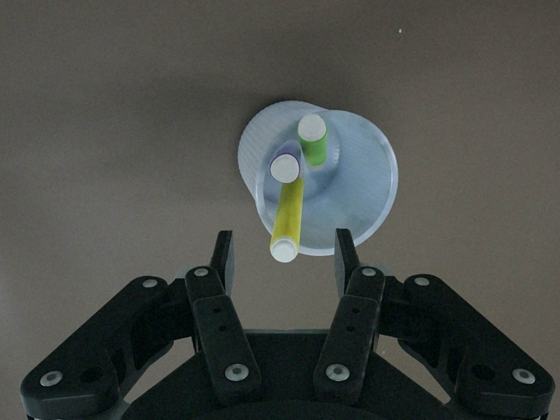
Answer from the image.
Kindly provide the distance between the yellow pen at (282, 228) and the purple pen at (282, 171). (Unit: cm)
3.9
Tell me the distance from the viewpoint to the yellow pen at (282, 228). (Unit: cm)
26.0
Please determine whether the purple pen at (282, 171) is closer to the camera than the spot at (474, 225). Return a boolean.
True
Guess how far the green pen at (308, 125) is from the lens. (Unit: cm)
24.0
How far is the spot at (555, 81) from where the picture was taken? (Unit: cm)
41.1
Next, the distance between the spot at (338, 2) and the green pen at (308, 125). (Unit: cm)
15.6
